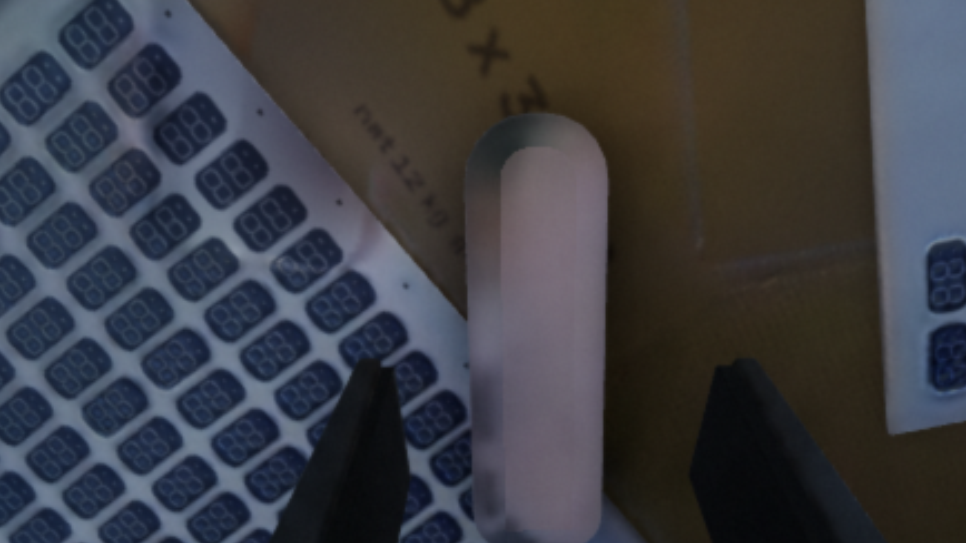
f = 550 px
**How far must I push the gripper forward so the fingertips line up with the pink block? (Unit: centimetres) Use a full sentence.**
The axial distance from the jaws to the pink block is 2.2cm.

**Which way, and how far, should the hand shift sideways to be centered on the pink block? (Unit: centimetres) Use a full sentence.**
The left/right displacement of the pink block relative to the tool tip is 0.3cm to the left.

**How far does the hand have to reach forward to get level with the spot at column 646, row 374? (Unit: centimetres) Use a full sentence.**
Ignoring sideways offset, the spot at column 646, row 374 is ahead of the fingertips along the gripper's axis by 3.7cm.

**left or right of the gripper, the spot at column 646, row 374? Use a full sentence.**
Measured against the claw, the spot at column 646, row 374 lies right.

